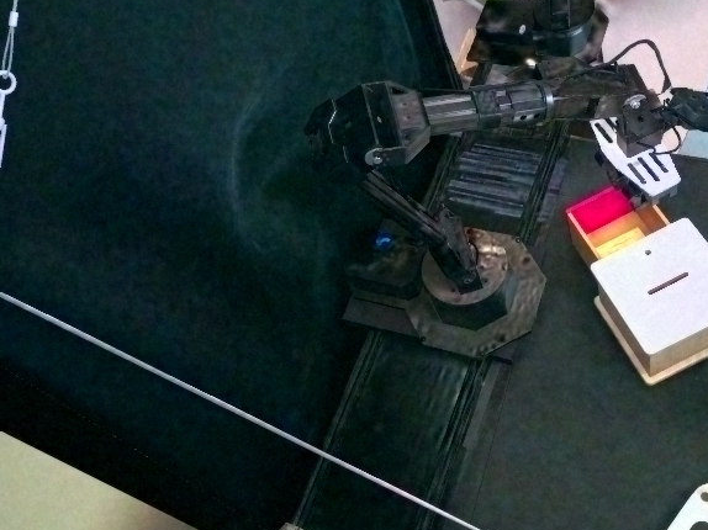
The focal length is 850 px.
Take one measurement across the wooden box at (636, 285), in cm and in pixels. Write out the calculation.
Actual span ≈ 18.4 cm
Edges: (598, 310), (706, 241)
Span in the image = √((706 - 598)² + (310 - 241)²) = 128 px
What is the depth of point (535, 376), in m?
1.200
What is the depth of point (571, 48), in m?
1.446
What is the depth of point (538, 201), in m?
1.332
